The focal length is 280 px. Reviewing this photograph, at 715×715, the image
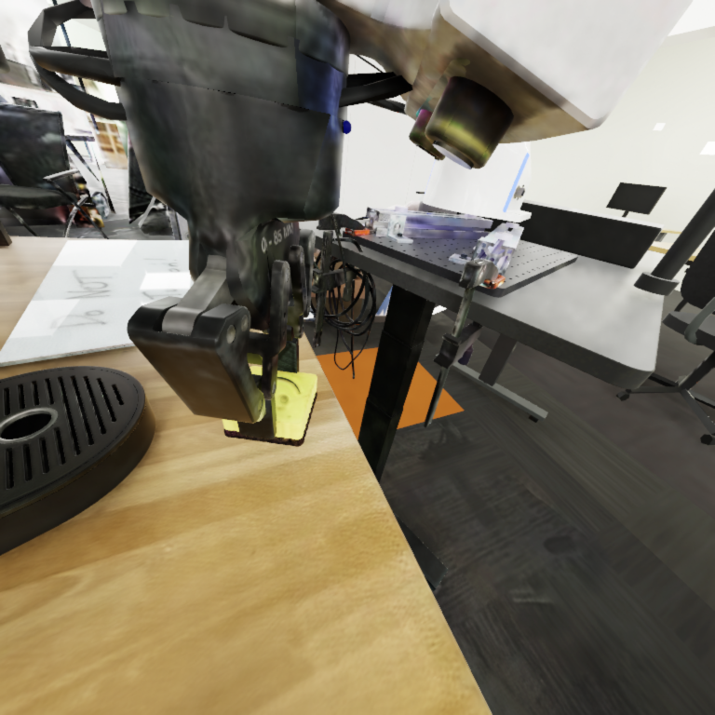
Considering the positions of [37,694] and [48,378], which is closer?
[37,694]

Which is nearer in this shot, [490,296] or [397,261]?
[490,296]

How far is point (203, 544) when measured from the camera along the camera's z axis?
15.6 cm

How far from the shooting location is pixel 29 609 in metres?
0.127

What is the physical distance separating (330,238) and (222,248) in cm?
39.5

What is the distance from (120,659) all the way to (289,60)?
229 mm

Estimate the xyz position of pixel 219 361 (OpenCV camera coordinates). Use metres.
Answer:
(-0.042, 0.001, 0.085)

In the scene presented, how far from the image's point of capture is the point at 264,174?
0.280 ft

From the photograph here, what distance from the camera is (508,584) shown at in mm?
791

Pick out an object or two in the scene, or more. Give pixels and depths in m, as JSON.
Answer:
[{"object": "slotted drip tray", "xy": [72, 458], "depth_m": 0.155}]

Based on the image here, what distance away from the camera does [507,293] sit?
1.205ft

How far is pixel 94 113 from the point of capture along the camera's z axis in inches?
3.50

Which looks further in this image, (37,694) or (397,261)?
(397,261)

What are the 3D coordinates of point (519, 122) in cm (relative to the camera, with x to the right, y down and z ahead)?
(4.2, -6.1, 7.1)

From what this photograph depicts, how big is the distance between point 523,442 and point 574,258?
0.921 metres

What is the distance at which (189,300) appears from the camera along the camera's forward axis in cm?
8.8

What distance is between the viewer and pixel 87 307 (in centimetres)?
32.6

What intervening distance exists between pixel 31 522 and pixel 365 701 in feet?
0.600
